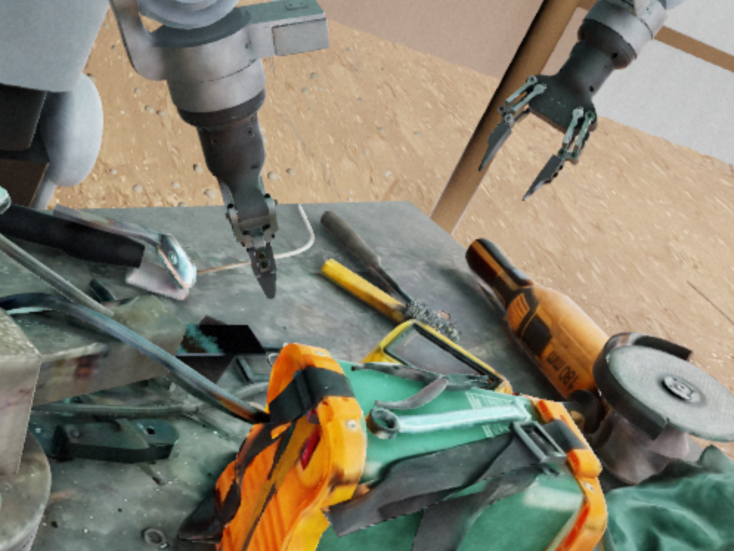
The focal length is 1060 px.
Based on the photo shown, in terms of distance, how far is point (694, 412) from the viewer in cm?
118.1

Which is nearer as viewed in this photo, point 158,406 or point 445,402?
point 445,402

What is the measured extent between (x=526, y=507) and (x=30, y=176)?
75.9 centimetres

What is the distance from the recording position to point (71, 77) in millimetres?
1171

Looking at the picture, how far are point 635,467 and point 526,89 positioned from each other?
447mm

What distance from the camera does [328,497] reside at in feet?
2.285

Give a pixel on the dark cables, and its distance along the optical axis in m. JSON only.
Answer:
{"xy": [228, 398], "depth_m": 0.763}

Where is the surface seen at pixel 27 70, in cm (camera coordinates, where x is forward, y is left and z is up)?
(113.1, 36.2, 21.8)

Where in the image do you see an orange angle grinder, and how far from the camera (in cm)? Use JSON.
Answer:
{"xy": [631, 372], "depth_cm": 121.0}

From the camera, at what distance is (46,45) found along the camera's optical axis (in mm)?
1123

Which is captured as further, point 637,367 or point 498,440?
point 637,367

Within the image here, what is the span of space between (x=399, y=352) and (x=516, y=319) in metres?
0.320

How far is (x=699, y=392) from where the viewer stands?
1230mm

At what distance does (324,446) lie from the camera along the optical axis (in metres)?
0.719

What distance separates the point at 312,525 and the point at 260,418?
0.306ft

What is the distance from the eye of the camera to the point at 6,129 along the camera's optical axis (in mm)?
1198

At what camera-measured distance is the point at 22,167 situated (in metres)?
1.237

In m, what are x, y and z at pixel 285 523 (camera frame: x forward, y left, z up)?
(0.751, 0.059, -0.179)

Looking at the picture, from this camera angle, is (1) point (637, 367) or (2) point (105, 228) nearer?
(2) point (105, 228)
